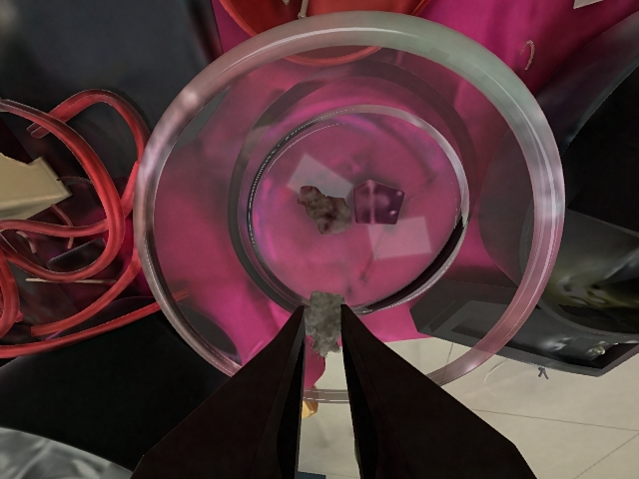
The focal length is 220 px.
the spot at <77, 319> z distance from camera - 5.9 in.
the spot at <550, 359> z distance from camera - 5.6 in.
the spot at <153, 374> z distance from camera - 5.2 in.
the spot at <602, 89> z distance from camera - 2.9 in.
the spot at <59, 325> z distance from camera - 5.7 in.
the spot at <358, 419> z distance from camera - 3.1 in.
